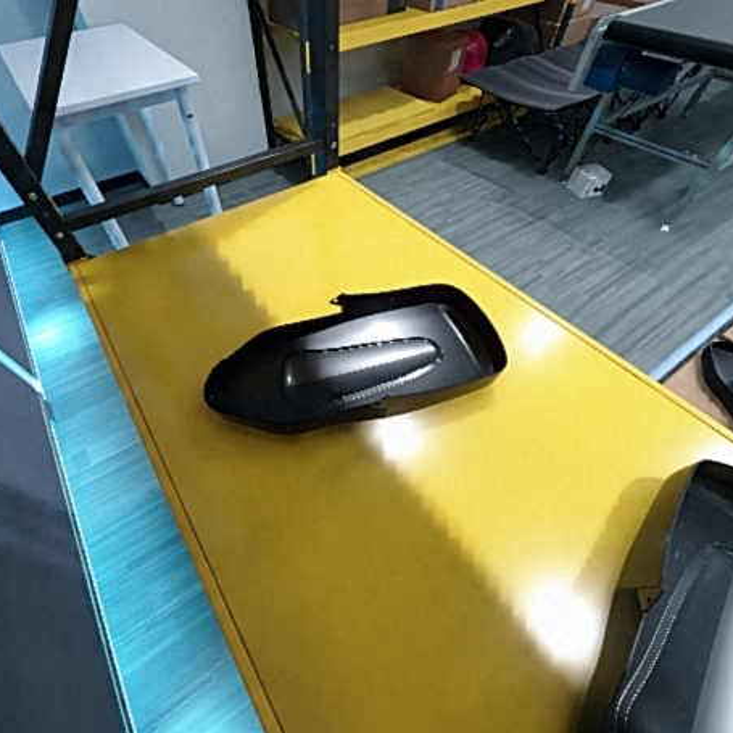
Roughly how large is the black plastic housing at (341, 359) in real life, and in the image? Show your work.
Real size: about 33.1 cm
Edge pixels: (204, 386), (497, 330)
Size in pixels = sqrt((497 - 204)^2 + (386 - 330)^2) = 298 px
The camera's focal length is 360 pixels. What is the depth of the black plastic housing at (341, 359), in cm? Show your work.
Depth = focal length * real size / size in pixels = 360 * 33.1 / 298 = 40.0 cm
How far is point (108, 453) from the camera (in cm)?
119.6
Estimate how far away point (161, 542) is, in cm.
103.5
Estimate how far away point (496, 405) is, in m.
0.382
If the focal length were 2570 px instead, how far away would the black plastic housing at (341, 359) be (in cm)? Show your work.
Depth = focal length * real size / size in pixels = 2570 * 33.1 / 298 = 285.5 cm
